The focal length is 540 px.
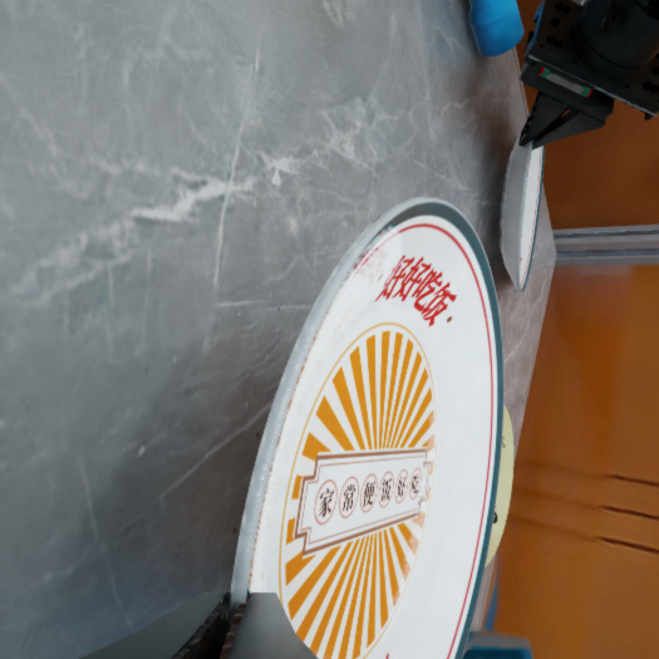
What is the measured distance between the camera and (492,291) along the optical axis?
8.18 inches

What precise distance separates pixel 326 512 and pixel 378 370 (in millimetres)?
45

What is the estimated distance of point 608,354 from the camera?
72.7 centimetres

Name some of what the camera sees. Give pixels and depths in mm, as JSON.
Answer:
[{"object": "white plate", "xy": [333, 467], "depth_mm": 145}]

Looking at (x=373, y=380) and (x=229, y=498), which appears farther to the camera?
(x=229, y=498)

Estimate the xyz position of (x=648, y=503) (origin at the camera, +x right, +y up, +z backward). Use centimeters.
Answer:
(35.1, -19.2, -60.6)

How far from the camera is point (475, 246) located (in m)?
0.185

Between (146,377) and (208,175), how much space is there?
85mm

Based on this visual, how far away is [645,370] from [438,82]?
0.484 m

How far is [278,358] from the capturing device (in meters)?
0.263

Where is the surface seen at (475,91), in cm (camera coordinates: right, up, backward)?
(12.8, 20.9, -48.2)

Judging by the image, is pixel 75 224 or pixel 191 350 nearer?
pixel 75 224

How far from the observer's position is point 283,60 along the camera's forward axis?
257 mm

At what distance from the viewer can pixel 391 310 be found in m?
0.169

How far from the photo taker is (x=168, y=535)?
0.210m

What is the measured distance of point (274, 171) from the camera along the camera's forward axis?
0.255 meters

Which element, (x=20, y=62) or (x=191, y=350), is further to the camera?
(x=191, y=350)

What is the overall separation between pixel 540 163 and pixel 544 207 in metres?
0.145
